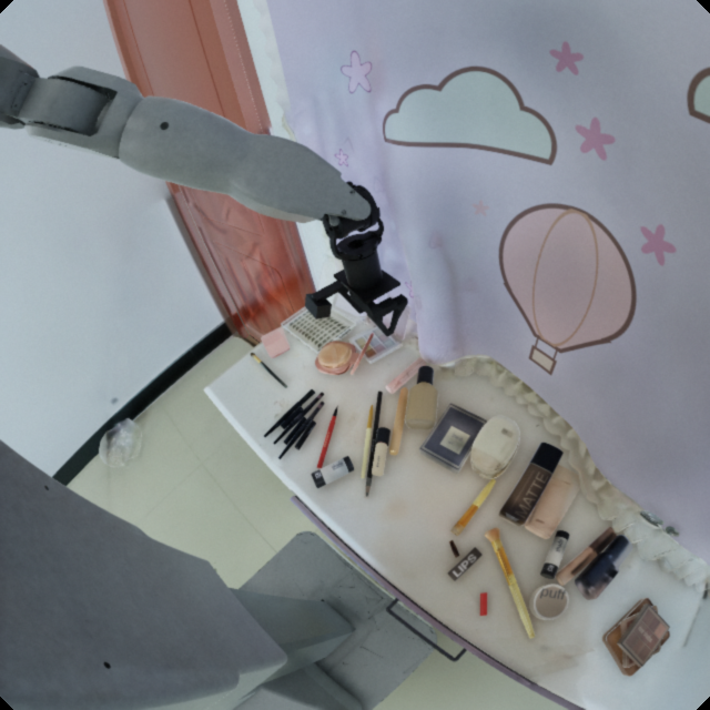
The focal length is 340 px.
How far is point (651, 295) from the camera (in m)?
0.236
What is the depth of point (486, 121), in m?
0.290
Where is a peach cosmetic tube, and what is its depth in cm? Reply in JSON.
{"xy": [559, 487], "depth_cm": 38.7}
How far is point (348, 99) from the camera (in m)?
0.387
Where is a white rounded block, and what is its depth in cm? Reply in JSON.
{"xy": [488, 453], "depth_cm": 42.7}
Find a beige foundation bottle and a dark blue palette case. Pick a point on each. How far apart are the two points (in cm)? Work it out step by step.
Beige foundation bottle: at (421, 414), depth ≈ 49.4 cm
Dark blue palette case: at (440, 440), depth ≈ 47.3 cm
Gap in the image plane ≈ 4.6 cm
Depth gap = 49.4 - 47.3 = 2.1 cm
Distance = √(gap in the image plane² + depth gap²) = √(4.6² + 2.1²) = 5.1 cm
